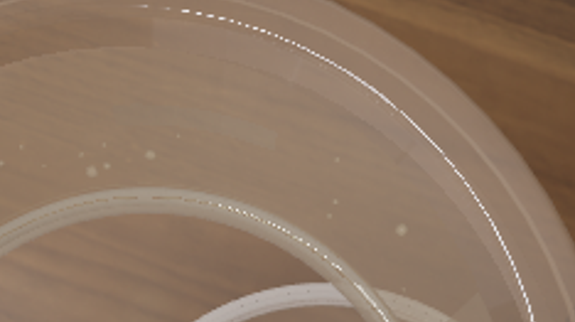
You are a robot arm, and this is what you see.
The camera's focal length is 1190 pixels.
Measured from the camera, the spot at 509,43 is 39.2 cm away.
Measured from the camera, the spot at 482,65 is 38.9 cm away.
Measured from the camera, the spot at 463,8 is 39.3 cm away.
